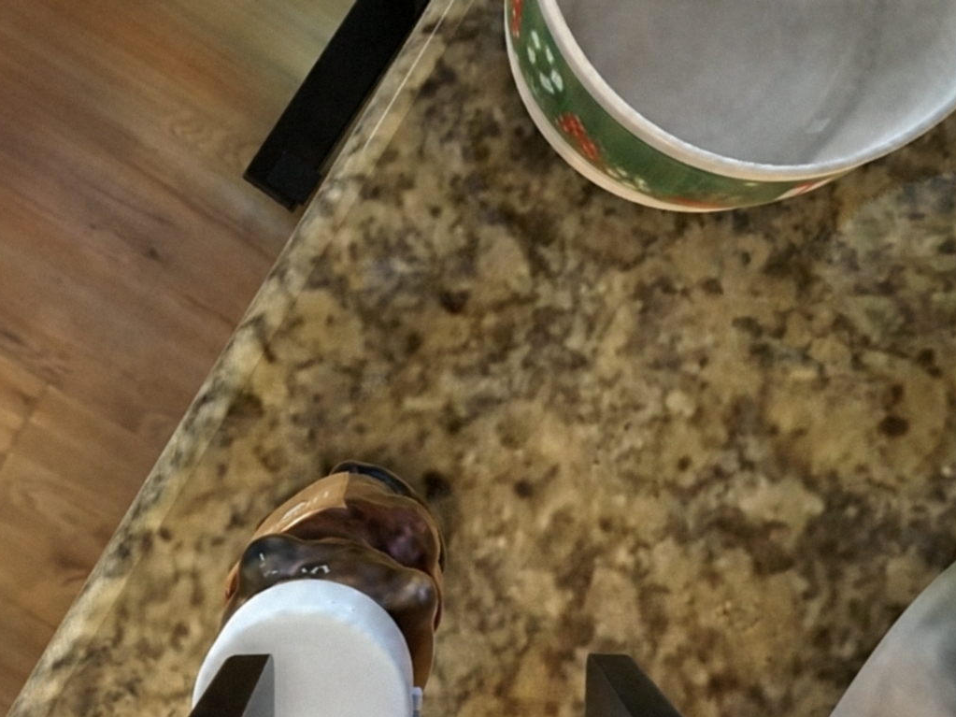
Operator: How much should the end effector move right or left, up or down, and forward or back to get to the spot at <412, 618>?
Robot: 0.002 metres to the left, 0.003 metres up and 0.044 metres forward.
Operator: How far ahead of your fingertips is the spot at <848, 617>, counting only the way the gripper faces?
a: 0.357 metres
b: 0.110 metres
c: 0.241 metres
d: 0.163 metres
Robot: d
Operator: How far is the spot at <772, 308> from where the fingertips are?
a: 0.099 metres
b: 0.213 metres
Robot: b
Operator: What lateral correction lines the TCP up with the spot at <848, 617>?
a: 0.148 metres to the left
b: 0.148 metres to the right
Robot: b
